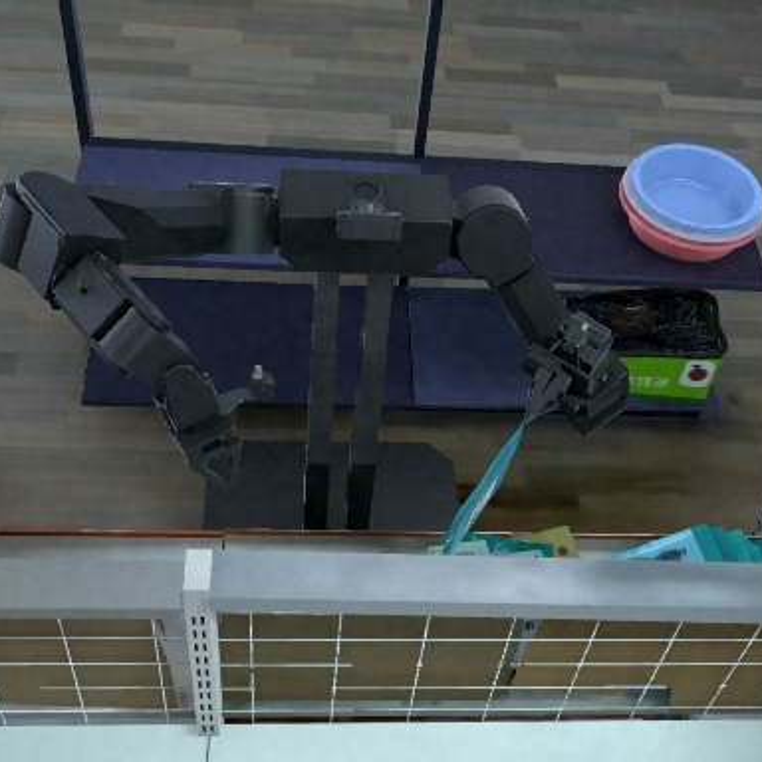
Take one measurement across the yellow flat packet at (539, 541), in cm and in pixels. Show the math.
True span ≈ 8.8 cm
Edge pixels: (519, 541), (573, 541)
Span in pixels = 573 − 519 = 54 px
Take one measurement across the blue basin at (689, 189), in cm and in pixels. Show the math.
True span ≈ 34.5 cm
Edge pixels: (633, 167), (761, 210)
Span in pixels = √((761 − 633)² + (210 − 167)²) = 135 px
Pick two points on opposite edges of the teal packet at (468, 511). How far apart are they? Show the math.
True span ≈ 18.5 cm
Edge pixels: (442, 550), (517, 443)
Span in pixels = √((517 − 442)² + (550 − 443)²) = 131 px
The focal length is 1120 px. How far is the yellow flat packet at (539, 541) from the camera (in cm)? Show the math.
Distance = focal length × true span / span in pixels = 1120 × 8.8 / 54 = 182.5 cm
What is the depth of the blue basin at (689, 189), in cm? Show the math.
Distance = focal length × true span / span in pixels = 1120 × 34.5 / 135 = 286.2 cm
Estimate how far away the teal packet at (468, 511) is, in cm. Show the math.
Distance = focal length × true span / span in pixels = 1120 × 18.5 / 131 = 158.2 cm
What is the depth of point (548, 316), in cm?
181.2
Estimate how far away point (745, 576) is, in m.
1.413
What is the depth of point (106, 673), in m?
1.497
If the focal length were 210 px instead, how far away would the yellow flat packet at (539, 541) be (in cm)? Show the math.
Distance = focal length × true span / span in pixels = 210 × 8.8 / 54 = 34.2 cm
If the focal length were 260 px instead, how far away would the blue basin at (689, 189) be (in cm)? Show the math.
Distance = focal length × true span / span in pixels = 260 × 34.5 / 135 = 66.4 cm
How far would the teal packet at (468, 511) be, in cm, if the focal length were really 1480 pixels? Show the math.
Distance = focal length × true span / span in pixels = 1480 × 18.5 / 131 = 209.0 cm
